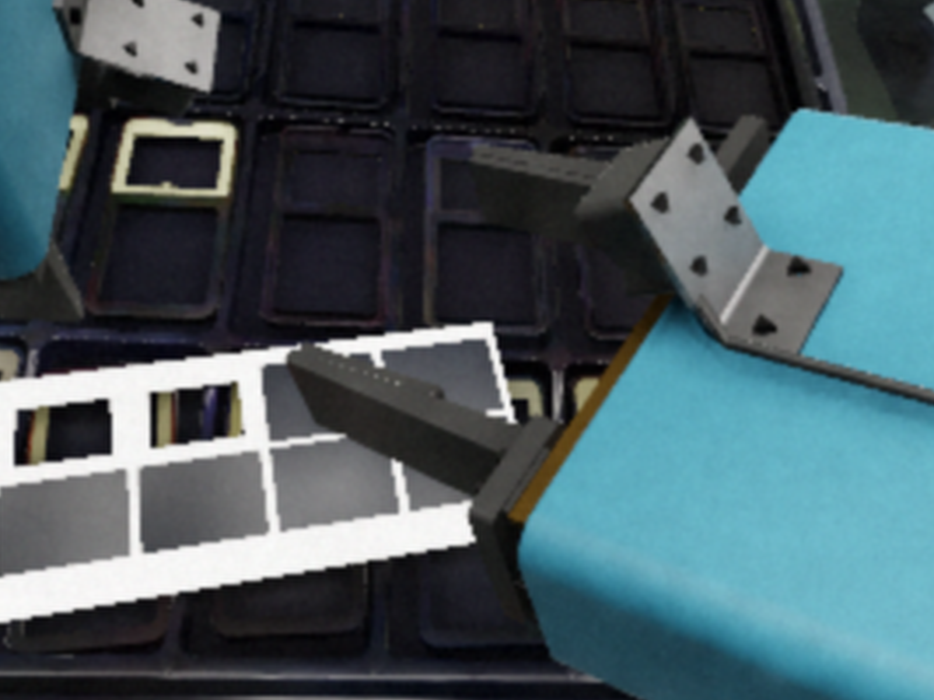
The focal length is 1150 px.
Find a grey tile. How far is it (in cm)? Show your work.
Position in the image: (43, 544)
Edge pixels: (56, 480), (69, 566)
Size in the image = √((69 - 56)² + (566 - 480)²) = 87 px
Physical size ≈ 3.0 cm
Depth = focal length · physical size / size in the image = 1150 · 3.0 / 87 = 39.7 cm
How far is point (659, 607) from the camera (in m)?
0.19
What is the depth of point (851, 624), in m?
0.18
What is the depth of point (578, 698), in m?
0.37
